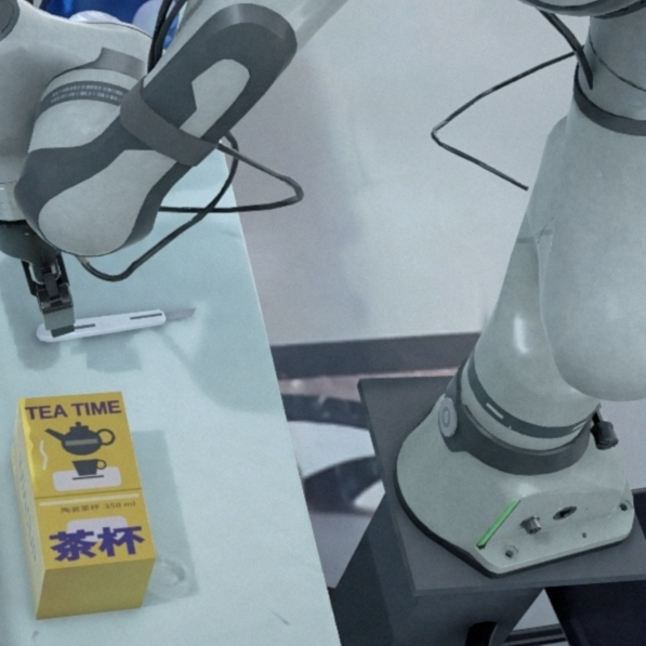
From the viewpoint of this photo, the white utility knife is 1.4 m away.
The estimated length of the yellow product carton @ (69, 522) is 0.2 m.
